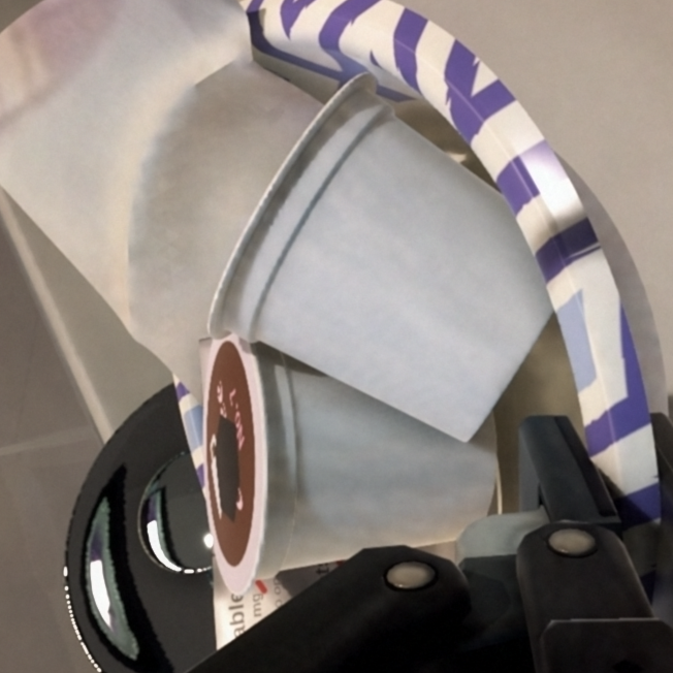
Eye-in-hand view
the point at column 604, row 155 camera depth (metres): 0.430
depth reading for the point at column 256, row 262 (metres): 0.172
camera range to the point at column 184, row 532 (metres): 0.371
